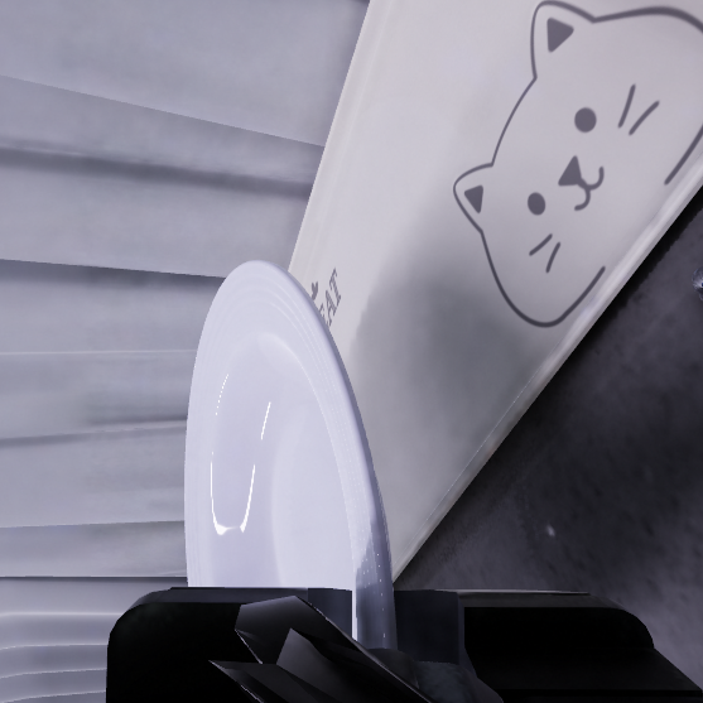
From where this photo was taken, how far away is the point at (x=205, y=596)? 0.084 meters from the camera.
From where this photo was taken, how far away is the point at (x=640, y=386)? 0.192 meters from the camera.
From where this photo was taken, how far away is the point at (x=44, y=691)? 1.087 meters from the camera.
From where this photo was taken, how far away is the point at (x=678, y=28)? 0.176 meters from the camera.
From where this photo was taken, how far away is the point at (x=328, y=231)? 0.434 meters from the camera.
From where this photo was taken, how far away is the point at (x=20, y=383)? 0.532 meters from the camera.
